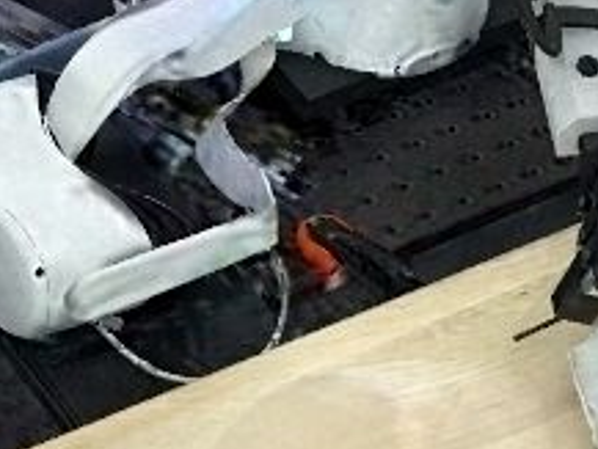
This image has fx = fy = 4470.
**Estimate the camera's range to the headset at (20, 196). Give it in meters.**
2.43 m.

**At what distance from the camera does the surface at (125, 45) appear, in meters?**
2.45 m.

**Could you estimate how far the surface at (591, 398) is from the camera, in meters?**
2.30 m.

